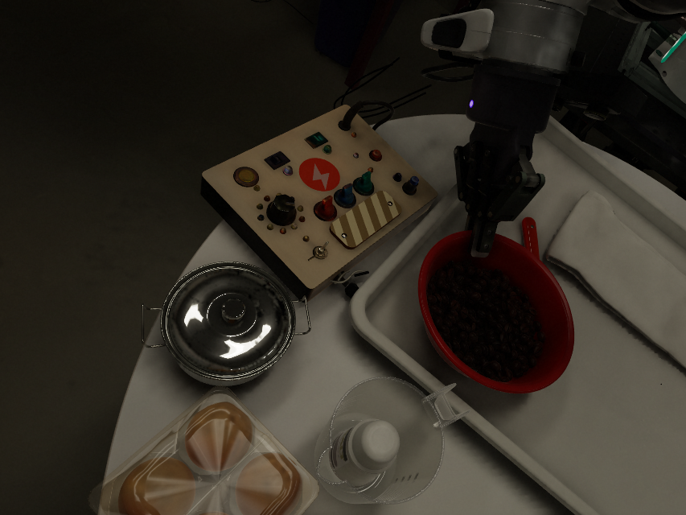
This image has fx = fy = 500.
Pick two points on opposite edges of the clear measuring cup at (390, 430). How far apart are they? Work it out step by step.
Physical span ≈ 8.9 cm
Edges: (353, 503), (414, 386)
Apparent span = √((414 - 353)² + (503 - 386)²) = 132 px
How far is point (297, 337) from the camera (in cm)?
44.1
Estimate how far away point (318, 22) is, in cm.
168.3
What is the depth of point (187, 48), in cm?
155.5
